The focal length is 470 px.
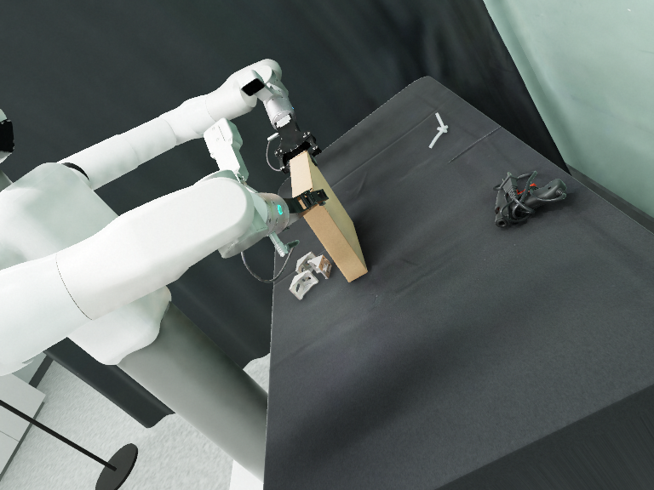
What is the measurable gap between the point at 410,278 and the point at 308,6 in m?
1.124

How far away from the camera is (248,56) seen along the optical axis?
1.601 meters

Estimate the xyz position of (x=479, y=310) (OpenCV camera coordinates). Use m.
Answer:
(0.206, 0.090, 0.637)

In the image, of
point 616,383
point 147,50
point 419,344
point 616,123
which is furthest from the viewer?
point 147,50

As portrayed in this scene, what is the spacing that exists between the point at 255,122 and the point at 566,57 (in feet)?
3.382

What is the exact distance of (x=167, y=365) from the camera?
3.204 feet

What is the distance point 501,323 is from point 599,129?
39.48 inches

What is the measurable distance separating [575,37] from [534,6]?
15.8cm

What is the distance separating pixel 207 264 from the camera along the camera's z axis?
6.713 ft

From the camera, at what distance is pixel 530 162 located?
80.1cm

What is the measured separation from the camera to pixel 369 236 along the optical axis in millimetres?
967

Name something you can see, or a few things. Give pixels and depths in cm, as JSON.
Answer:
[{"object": "silver angle bracket", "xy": [308, 285], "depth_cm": 97.1}, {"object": "brown cardboard box", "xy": [328, 222], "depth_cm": 81.3}]

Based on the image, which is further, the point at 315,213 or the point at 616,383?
the point at 315,213

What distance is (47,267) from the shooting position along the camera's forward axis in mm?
440

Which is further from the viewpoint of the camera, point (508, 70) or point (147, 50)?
point (147, 50)

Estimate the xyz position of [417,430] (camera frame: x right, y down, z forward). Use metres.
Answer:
(0.109, 0.222, 0.563)

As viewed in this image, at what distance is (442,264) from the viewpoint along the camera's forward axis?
2.474 feet

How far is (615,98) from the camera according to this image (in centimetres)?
112.7
